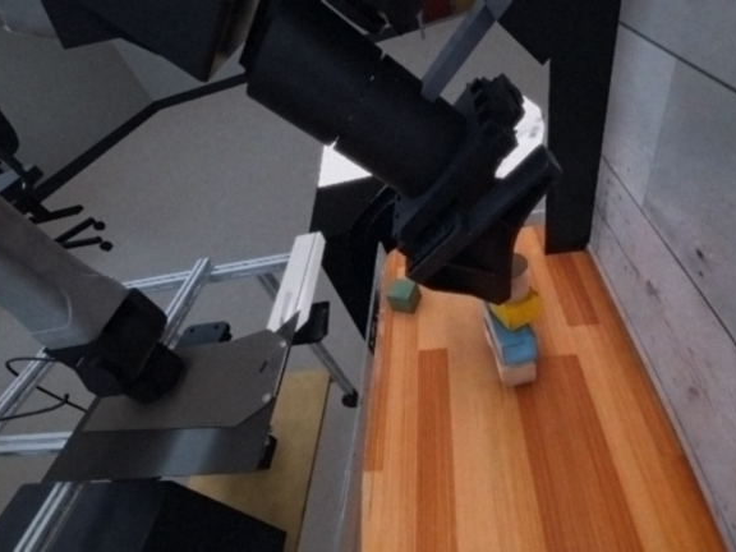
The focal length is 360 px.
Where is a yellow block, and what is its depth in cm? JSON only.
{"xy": [506, 314], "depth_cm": 29.4}
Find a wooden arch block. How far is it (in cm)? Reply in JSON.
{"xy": [514, 376], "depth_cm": 32.2}
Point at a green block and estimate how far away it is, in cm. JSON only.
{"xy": [398, 298], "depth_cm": 41.2}
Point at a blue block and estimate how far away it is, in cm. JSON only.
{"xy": [516, 345], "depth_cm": 29.8}
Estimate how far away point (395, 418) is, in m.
0.34
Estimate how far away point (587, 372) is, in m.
0.33
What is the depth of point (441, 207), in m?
0.20
